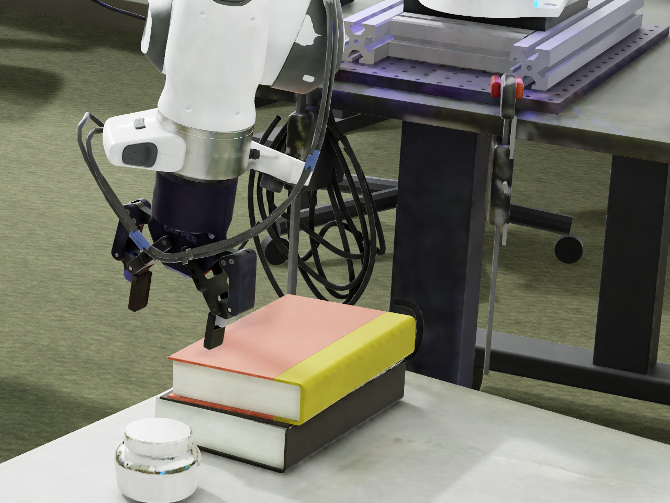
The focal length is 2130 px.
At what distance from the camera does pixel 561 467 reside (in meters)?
2.106

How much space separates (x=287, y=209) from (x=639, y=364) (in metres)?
1.075

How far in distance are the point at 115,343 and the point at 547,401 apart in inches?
29.37

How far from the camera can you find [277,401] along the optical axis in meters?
2.047

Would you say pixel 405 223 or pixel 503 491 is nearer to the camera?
pixel 503 491

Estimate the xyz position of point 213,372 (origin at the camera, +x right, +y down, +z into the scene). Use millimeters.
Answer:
(-118, 117, 2074)

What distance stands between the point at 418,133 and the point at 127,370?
1.267 m

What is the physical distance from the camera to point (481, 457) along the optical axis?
6.950ft

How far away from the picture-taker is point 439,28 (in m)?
2.396

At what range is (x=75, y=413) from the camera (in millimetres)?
3352

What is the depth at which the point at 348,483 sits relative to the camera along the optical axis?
2041 millimetres

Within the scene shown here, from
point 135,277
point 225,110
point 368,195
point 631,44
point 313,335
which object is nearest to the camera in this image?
point 225,110

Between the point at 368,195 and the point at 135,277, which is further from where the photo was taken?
the point at 368,195

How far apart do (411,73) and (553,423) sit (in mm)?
427

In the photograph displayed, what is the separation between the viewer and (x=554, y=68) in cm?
235.9

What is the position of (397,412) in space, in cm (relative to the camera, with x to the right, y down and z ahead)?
(6.5, 16.8, 222.2)

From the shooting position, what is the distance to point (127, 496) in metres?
1.976
